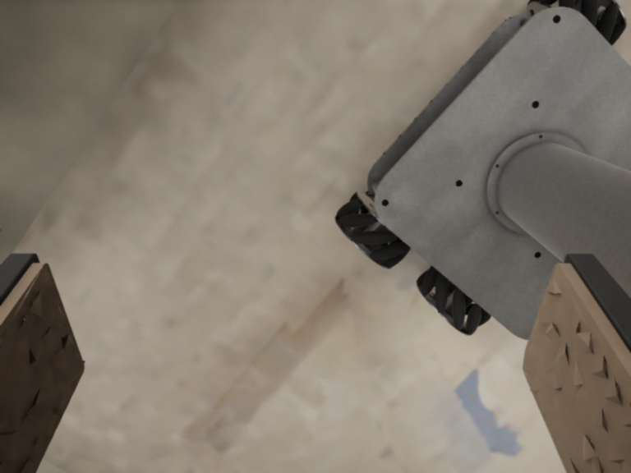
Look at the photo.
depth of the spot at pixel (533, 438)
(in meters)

~1.526 meters

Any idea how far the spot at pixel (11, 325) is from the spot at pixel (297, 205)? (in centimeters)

~121.9 centimeters

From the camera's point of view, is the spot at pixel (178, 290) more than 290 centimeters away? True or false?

false

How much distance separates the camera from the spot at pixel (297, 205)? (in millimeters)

~1288 millimeters

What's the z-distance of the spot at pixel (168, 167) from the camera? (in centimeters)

~125.5 centimeters

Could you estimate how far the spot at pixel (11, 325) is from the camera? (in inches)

~2.8 inches

